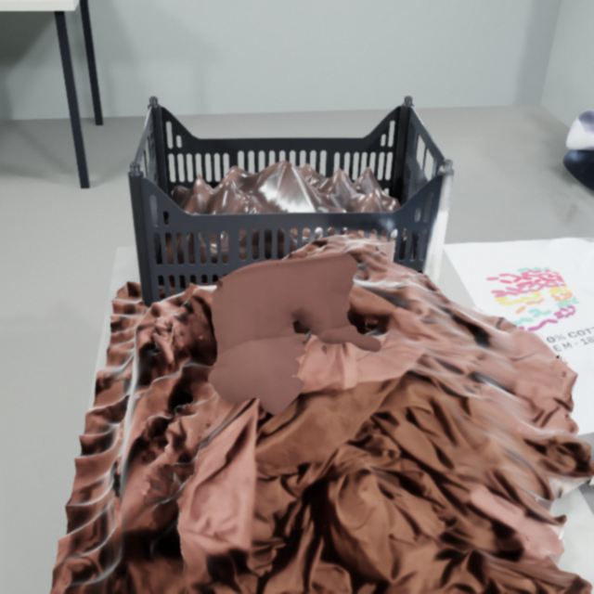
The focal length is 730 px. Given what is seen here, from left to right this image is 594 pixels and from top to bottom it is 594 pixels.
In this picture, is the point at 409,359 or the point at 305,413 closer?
the point at 305,413

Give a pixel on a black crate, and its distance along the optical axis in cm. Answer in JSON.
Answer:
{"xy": [417, 193], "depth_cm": 97.0}

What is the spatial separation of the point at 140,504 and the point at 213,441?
0.317ft

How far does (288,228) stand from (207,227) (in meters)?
0.108

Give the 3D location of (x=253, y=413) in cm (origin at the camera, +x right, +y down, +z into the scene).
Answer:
(-3.7, 9.9, 62.6)

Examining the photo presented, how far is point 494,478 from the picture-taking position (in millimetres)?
669

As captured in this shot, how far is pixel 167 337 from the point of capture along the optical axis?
70.4 cm

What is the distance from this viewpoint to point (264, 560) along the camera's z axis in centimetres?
62.1

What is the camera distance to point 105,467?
2.574 feet

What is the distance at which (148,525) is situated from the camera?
626 millimetres

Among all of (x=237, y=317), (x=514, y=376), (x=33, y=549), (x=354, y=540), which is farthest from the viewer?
(x=33, y=549)

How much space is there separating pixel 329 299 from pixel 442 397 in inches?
5.46

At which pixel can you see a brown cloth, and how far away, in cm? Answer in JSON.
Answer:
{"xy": [251, 342], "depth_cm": 64.4}

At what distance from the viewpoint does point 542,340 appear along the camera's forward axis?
3.166 ft

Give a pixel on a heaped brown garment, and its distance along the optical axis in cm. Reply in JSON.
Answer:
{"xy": [422, 358], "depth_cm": 71.0}

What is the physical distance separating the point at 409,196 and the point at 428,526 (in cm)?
67.5

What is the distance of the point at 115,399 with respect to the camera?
2.886 feet

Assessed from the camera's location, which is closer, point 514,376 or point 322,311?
point 322,311

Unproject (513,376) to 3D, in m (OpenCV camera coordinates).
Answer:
(0.258, 0.094, 0.874)

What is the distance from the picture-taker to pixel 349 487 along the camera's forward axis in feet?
2.004
